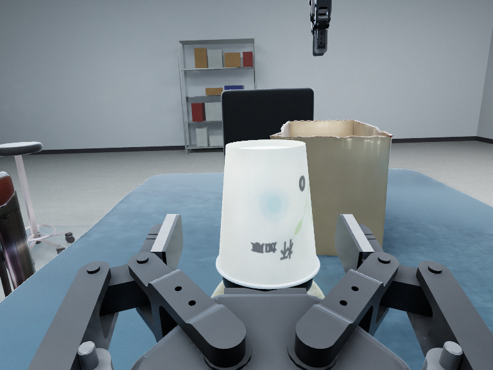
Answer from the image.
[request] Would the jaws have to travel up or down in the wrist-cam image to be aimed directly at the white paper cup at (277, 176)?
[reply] Up
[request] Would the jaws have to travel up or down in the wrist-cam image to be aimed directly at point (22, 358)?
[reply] Down
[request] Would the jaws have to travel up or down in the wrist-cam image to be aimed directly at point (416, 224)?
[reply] Down
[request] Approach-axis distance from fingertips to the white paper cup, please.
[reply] Roughly 17 millimeters
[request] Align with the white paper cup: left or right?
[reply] Right
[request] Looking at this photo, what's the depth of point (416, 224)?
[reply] Roughly 539 millimeters
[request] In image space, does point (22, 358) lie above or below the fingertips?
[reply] Below
